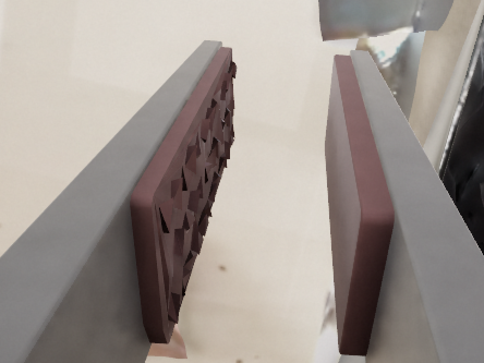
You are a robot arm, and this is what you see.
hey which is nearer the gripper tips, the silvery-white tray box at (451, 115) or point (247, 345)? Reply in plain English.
Closer one's the silvery-white tray box at (451, 115).
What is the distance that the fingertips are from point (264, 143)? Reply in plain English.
Around 0.131 meters, I'd say.
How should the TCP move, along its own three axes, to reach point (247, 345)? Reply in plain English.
Measured from the fingertips in the tool frame, point (247, 345) lies 0.024 meters left, 0.164 meters down and 0.082 meters forward.
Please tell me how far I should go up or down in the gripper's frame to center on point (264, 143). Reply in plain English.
In the gripper's frame, the vertical correction needed to align with point (264, 143) is 0.063 meters down.
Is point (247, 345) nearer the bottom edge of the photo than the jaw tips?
Yes.
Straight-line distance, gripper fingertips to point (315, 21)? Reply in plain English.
Point (315, 21) is 0.131 meters away.
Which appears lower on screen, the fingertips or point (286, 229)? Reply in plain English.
In the 2D image, point (286, 229) appears lower than the fingertips.
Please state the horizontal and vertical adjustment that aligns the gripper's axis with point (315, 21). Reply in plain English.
The gripper should go 0.008 meters right and 0.011 meters down.
